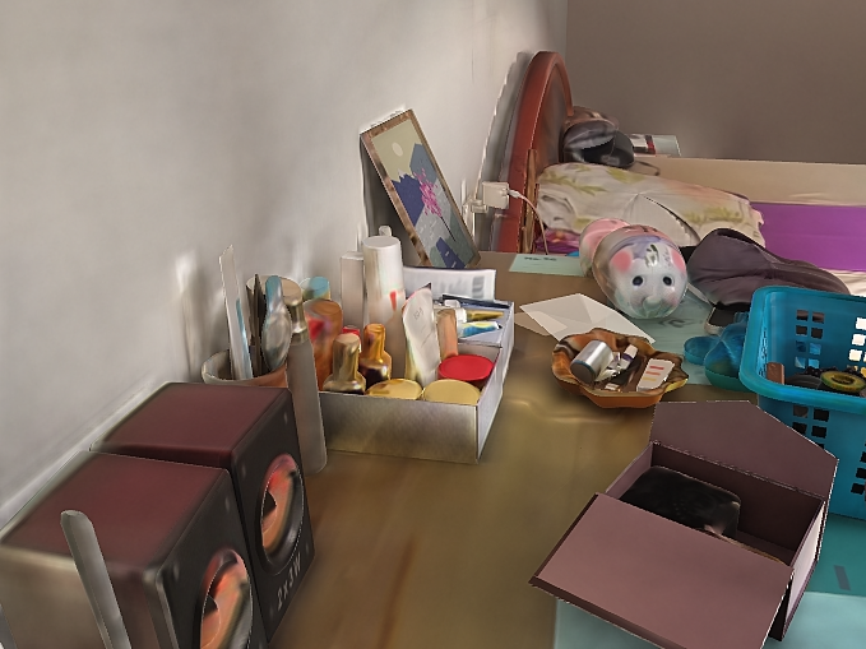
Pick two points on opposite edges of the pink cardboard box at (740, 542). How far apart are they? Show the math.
Physical size ≈ 15.9 cm
Edge pixels: (613, 480), (810, 576)
Apparent size = √((810 - 613)² + (576 - 480)²) = 219 px
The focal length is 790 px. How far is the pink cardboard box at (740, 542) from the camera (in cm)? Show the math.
Distance from the camera = focal length × physical size / apparent size = 790 × 15.9 / 219 = 57.4 cm
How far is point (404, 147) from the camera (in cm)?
114.4
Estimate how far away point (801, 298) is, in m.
0.81
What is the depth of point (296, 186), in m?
0.84
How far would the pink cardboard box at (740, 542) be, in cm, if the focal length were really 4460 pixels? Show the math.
Distance from the camera = focal length × physical size / apparent size = 4460 × 15.9 / 219 = 323.8 cm
